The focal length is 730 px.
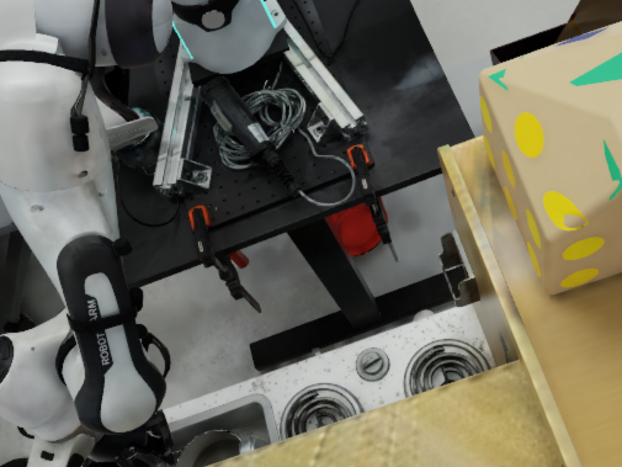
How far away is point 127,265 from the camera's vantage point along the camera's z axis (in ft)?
3.83

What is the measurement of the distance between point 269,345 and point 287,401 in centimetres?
63.9

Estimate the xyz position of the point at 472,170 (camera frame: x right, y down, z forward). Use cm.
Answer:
(16.3, -6.3, 72.7)

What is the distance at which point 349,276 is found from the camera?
1490 mm

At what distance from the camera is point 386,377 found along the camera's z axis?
1.11 metres

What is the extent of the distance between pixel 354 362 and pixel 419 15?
1336mm

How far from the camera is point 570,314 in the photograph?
0.64 metres

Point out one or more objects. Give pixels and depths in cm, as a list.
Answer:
- grey cable (272, 95): 117.8 cm

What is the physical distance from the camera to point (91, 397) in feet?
2.60

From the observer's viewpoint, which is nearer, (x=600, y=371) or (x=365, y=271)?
(x=600, y=371)

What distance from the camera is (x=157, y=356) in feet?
6.20

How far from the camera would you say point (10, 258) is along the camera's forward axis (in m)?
1.98

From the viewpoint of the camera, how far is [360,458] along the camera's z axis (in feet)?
2.15

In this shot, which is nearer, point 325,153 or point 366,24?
point 325,153

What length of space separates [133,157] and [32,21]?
537mm

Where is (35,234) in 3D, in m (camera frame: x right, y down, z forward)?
(-0.265, 0.002, 0.726)

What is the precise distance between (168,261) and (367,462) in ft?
1.94
